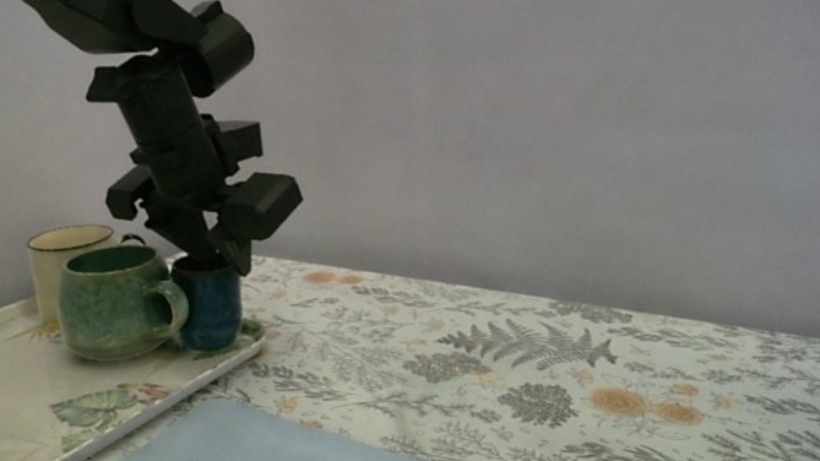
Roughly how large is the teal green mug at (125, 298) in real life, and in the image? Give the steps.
True span ≈ 11.9 cm
Opposite edges: (57, 316), (178, 286)
Span in pixels = √((178 - 57)² + (316 - 286)²) = 125 px
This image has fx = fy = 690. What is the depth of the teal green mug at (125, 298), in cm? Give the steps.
Depth = focal length × true span / span in pixels = 690 × 11.9 / 125 = 65.7 cm
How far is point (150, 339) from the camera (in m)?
0.64
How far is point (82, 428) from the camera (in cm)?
53.4
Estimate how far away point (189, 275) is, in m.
0.63
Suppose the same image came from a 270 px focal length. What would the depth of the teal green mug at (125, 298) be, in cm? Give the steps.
Depth = focal length × true span / span in pixels = 270 × 11.9 / 125 = 25.7 cm
